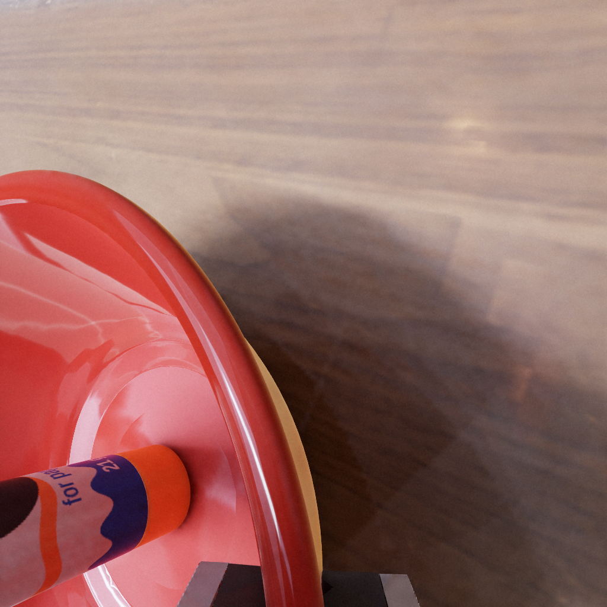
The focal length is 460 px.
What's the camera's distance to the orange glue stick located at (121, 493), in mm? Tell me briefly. It's about 114 millimetres away.
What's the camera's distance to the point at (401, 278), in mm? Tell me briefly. It's about 125 millimetres away.
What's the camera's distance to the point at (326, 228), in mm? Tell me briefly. It's about 139 millimetres away.
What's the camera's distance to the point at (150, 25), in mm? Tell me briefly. It's about 190 millimetres away.
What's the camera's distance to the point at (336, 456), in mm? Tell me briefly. It's about 129 millimetres away.
